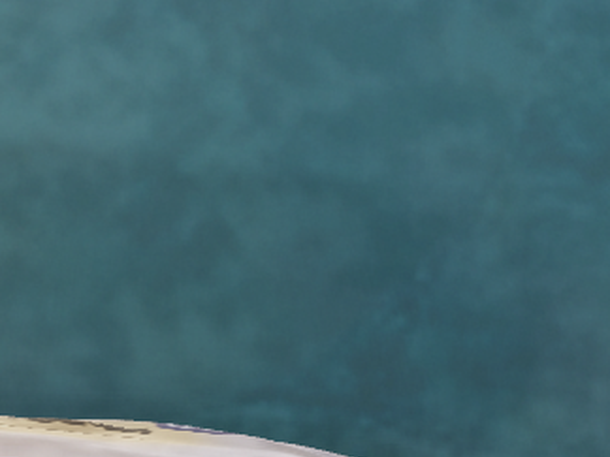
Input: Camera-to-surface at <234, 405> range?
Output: 35.5 centimetres
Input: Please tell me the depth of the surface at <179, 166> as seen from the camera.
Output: 35.9 centimetres
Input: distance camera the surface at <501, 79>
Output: 37.4 centimetres
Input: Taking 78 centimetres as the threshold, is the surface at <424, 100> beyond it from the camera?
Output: no
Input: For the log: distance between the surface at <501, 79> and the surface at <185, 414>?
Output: 13.5 centimetres
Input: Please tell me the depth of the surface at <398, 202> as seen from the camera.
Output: 36.6 centimetres
